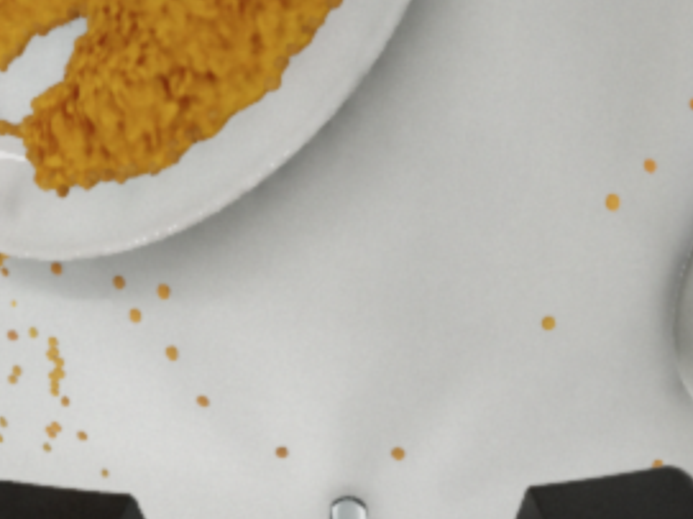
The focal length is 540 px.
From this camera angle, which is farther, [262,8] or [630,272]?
[630,272]

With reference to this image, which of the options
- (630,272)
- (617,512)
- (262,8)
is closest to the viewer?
(617,512)

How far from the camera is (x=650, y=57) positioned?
0.372 feet

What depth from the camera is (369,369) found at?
143 mm

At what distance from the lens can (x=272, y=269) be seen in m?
0.138

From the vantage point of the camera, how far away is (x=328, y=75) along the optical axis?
4.16 inches

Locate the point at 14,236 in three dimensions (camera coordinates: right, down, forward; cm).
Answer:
(-8.6, -0.7, 12.1)

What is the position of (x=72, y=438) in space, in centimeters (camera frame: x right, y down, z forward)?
(-9.5, 6.1, 16.2)

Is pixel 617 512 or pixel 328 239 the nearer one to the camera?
pixel 617 512

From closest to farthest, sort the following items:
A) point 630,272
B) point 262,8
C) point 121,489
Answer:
1. point 262,8
2. point 630,272
3. point 121,489

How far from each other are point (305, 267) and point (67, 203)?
64mm

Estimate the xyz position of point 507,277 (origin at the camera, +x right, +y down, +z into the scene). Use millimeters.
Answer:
(41, 4, 133)

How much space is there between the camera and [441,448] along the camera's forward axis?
0.149 m

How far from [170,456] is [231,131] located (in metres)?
0.107

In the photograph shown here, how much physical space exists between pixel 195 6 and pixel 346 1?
0.033 meters

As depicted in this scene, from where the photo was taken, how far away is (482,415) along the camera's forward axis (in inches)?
5.69

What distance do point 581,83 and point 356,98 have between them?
0.181 feet

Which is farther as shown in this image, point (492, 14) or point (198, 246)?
point (198, 246)

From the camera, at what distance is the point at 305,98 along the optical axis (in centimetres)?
10.8

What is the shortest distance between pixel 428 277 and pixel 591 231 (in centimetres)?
4.4

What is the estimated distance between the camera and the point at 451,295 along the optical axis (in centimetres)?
13.5

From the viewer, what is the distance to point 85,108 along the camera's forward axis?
11.7cm

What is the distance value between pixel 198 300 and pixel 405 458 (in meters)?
0.076
